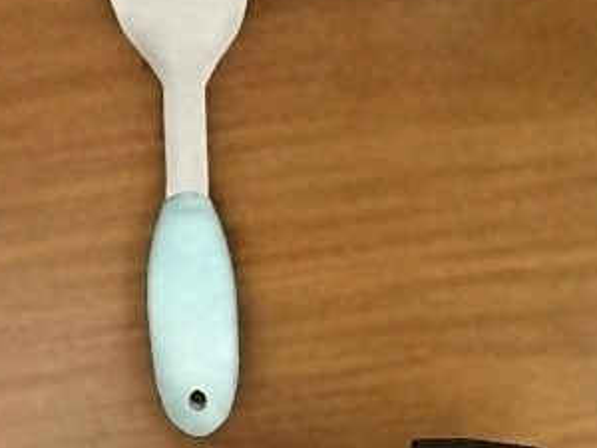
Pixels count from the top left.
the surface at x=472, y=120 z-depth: 15.7 cm.
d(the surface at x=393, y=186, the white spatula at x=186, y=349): 5.9 cm.
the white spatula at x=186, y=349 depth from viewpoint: 14.4 cm.
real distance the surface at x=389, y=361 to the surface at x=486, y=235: 3.7 cm.
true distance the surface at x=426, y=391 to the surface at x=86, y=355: 8.3 cm.
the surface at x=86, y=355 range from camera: 15.3 cm.
